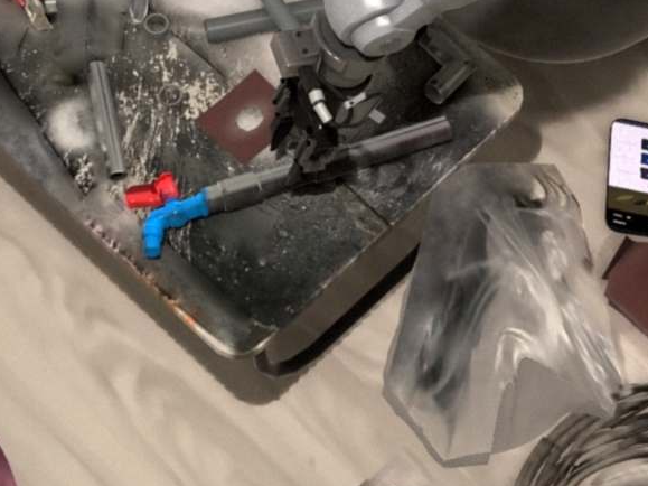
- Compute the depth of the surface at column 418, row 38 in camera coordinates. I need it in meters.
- 2.50 m.
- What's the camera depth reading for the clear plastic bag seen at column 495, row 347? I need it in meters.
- 2.46 m.
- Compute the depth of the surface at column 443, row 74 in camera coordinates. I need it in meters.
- 2.46 m.
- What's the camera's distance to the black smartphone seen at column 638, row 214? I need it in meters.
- 2.70 m.
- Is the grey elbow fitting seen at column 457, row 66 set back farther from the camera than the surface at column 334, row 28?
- Yes.
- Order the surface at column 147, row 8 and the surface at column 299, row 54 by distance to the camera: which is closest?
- The surface at column 299, row 54.
